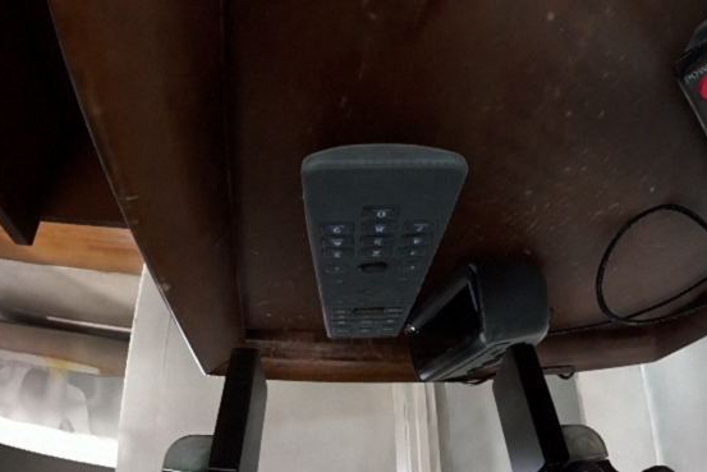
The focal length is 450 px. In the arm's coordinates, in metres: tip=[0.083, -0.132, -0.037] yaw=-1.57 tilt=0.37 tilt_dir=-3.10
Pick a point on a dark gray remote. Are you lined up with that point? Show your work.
Dark gray remote: at (357, 220)
Where the gripper would land: (376, 237)
Error right in the image ≈ -0.006 m
Error up in the image ≈ 0.011 m
Image right, in the arm's axes = (cos(yaw), sin(yaw)) = (cos(-1.57), sin(-1.57)) = (0.001, -1.000)
Image up, in the arm's axes = (-sin(yaw), cos(yaw)) = (1.000, 0.001)
Move = error right * image right + error up * image up = -0.006 * (0.001, -1.000) + 0.011 * (1.000, 0.001) = (0.011, 0.006) m
Target = tip + move = (0.083, -0.132) + (0.011, 0.006) = (0.094, -0.126) m
Length of the move = sqrt(0.011^2 + 0.006^2) = 0.013 m
Lined up (within 0.02 m)? 0.013 < 0.02, so yes
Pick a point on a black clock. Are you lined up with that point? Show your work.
Black clock: at (448, 322)
Where the gripper would land: (376, 237)
Error right in the image ≈ 0.045 m
Error up in the image ≈ -0.096 m
Image right, in the arm's axes = (cos(yaw), sin(yaw)) = (cos(-1.57), sin(-1.57)) = (0.001, -1.000)
Image up, in the arm's axes = (-sin(yaw), cos(yaw)) = (1.000, 0.001)
Move = error right * image right + error up * image up = 0.045 * (0.001, -1.000) + (-0.096) * (1.000, 0.001) = (-0.096, -0.045) m
Target = tip + move = (0.083, -0.132) + (-0.096, -0.045) = (-0.013, -0.177) m
Length of the move = sqrt((-0.096)^2 + (-0.045)^2) = 0.106 m
Lined up (within 0.02 m)? 0.106 >= 0.02, so no
